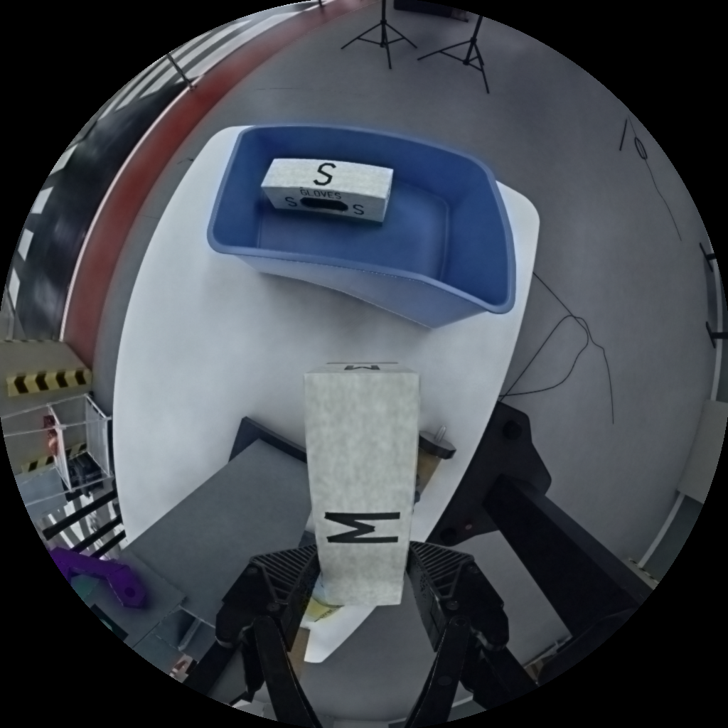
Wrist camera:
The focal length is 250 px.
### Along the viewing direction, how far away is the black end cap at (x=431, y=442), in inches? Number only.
10.0

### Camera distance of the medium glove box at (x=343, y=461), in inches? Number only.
3.7

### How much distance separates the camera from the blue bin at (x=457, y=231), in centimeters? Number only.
26.1

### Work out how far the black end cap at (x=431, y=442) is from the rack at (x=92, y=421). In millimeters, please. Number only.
1998

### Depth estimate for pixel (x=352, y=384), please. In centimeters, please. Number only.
9.2

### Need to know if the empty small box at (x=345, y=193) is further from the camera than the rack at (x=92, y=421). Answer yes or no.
No.

